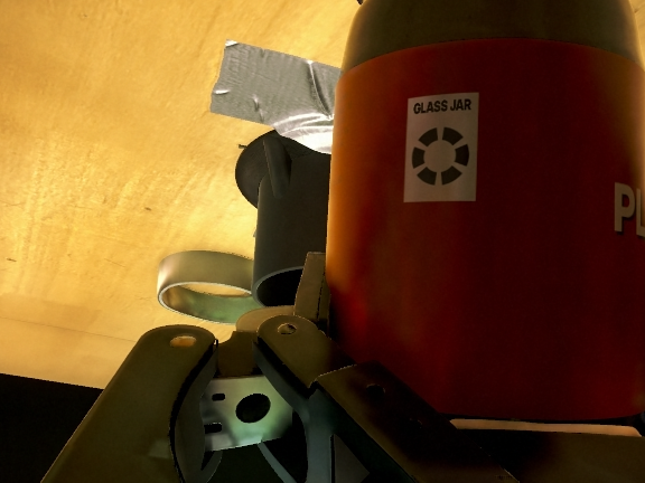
From the tape roll located at (204,304) to the surface at (585,406) it is 39.8 cm.
Of the tape roll located at (204,304) and the surface at (53,365), the one farther from the camera is the surface at (53,365).
Looking at the surface at (92,291) and the surface at (224,46), what sits nearer the lens is the surface at (224,46).
Seen from the camera, of the surface at (432,133) and the surface at (36,37) the further one is the surface at (36,37).
The depth at the surface at (585,406) is 11.3 cm.
A string stretched from the surface at (53,365) to the surface at (36,37) would measure 53.6 cm.
The 3D distance between the surface at (432,133) and the surface at (463,339) comes to 3.9 cm.
The estimated depth of the surface at (463,339) from the camera is 11.4 cm.
